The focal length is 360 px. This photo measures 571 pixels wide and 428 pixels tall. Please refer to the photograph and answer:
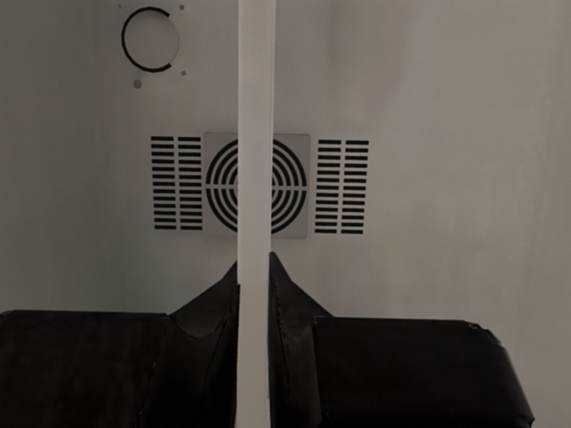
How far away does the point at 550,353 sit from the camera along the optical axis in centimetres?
31.6

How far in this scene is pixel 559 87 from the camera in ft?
1.013

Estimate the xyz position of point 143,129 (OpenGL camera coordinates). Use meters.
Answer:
(-0.128, 0.076, -0.318)

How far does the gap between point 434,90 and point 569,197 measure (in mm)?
141

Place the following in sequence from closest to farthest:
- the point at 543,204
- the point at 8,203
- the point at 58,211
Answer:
1. the point at 8,203
2. the point at 58,211
3. the point at 543,204

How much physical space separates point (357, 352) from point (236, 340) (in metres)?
0.080

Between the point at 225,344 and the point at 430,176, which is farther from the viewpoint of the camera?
the point at 430,176

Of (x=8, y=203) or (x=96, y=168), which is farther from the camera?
(x=96, y=168)

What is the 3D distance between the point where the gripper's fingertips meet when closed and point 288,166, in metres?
0.181

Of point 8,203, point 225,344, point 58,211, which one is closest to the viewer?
point 225,344

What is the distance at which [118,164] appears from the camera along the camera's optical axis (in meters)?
0.324

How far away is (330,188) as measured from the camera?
0.328 meters

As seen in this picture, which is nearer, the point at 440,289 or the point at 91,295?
the point at 91,295

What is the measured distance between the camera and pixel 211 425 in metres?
0.071

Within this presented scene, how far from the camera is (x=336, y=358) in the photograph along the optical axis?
3.4cm

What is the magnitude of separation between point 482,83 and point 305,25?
161 mm

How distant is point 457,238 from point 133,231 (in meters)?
0.305

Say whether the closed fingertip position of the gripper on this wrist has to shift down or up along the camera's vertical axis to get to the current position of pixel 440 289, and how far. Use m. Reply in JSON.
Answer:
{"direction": "down", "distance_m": 0.059}

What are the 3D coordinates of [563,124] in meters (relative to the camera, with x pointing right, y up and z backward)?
(0.235, 0.075, -0.306)

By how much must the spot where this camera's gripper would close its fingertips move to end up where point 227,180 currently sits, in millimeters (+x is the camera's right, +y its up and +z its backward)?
(-41, 44, -174)

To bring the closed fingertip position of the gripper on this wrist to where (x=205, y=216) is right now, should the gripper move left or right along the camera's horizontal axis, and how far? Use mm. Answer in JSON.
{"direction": "left", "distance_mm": 62}

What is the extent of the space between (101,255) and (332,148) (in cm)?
23.3

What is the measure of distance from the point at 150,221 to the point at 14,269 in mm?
123

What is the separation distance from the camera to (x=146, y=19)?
299mm

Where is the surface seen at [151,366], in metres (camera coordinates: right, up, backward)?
(-0.013, -0.015, -0.034)

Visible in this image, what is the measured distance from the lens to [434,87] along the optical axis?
0.313m

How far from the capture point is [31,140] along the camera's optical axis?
0.766ft
